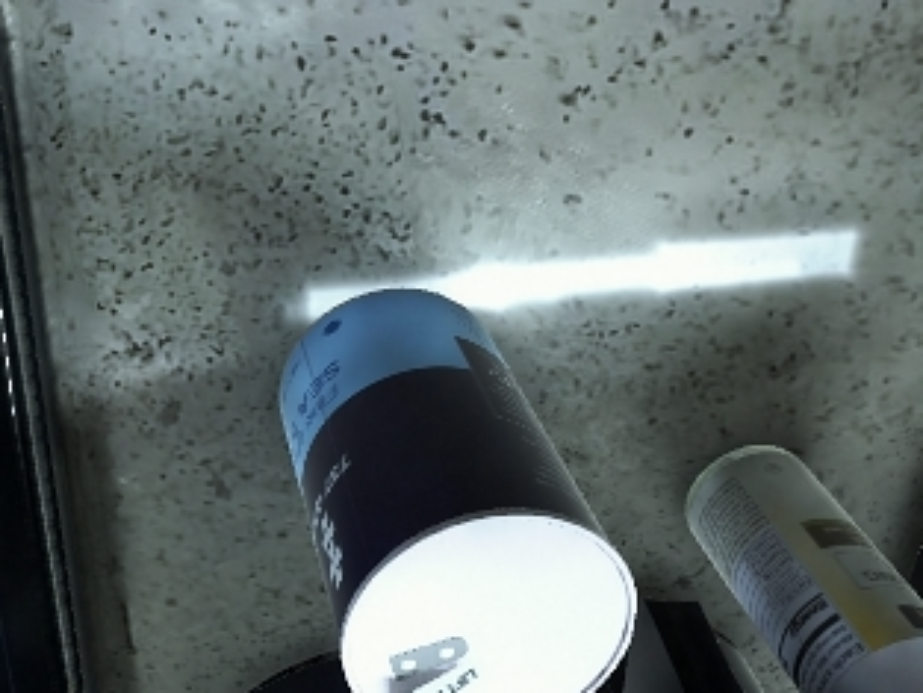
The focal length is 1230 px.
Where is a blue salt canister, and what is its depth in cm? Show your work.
Position in the image: (432, 455)
Endpoints: (324, 584), (554, 447)
Span in pixels = sqrt((554 - 324)**2 + (584 - 447)**2) = 268 px
Actual span ~ 8.1 cm
Distance = focal length * actual span / span in pixels = 1230 * 8.1 / 268 = 37.2 cm
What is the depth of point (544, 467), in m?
0.360
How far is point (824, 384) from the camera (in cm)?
49.5
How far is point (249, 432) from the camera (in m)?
0.469
